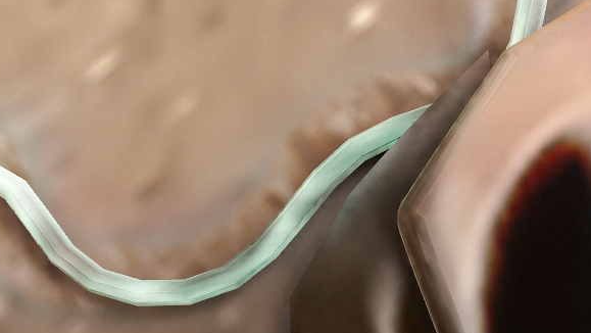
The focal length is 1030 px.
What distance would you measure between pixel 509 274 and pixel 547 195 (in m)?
0.01

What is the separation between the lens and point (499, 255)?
0.13 metres

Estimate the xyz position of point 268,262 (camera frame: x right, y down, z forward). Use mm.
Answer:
(-4, 15, 160)

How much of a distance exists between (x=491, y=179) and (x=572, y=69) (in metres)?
0.02

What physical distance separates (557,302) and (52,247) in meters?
0.08

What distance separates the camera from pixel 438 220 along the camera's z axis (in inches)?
5.26

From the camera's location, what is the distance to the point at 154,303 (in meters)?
0.16

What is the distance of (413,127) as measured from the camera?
0.15 meters

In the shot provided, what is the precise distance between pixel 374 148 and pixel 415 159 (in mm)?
18

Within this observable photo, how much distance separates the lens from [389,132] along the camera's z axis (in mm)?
161

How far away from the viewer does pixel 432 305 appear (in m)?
0.14

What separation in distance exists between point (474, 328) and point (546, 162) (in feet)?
0.08

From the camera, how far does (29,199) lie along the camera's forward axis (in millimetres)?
163

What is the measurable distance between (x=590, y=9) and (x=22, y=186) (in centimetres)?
9.0

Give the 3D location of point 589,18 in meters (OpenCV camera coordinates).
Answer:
(0.040, -0.020, 0.139)

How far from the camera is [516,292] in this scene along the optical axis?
0.439 feet

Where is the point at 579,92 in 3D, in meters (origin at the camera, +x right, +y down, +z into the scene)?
(0.038, -0.010, 0.137)

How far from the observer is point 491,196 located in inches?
5.29
